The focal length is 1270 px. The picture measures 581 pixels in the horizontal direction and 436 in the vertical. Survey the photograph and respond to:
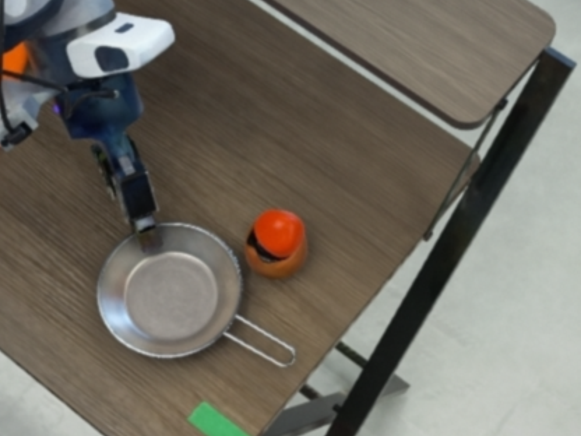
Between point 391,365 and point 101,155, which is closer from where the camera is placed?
point 101,155

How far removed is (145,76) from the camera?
132.0 centimetres

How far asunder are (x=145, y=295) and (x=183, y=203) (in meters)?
0.104

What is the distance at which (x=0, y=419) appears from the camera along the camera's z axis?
187.5 cm

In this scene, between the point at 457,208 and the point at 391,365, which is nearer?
the point at 457,208

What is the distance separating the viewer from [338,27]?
3.906 feet

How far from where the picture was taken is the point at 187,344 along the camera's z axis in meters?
1.181

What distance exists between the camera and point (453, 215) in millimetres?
1291

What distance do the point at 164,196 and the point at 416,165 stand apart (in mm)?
254

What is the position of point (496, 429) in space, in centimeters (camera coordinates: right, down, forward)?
(30.4, 31.2, 188.6)

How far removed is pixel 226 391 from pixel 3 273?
24.9 centimetres

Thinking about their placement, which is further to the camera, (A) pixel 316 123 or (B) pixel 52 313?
(A) pixel 316 123

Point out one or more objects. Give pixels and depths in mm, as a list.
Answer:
- steel frying pan (134, 285): 1218 mm

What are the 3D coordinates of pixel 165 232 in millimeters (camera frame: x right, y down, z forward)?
(-120, 14, 1224)

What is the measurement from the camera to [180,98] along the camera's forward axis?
130.9 cm

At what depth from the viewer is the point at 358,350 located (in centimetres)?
193.7

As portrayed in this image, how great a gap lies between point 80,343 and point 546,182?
1.073 meters

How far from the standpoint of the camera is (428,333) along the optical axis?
1950 millimetres
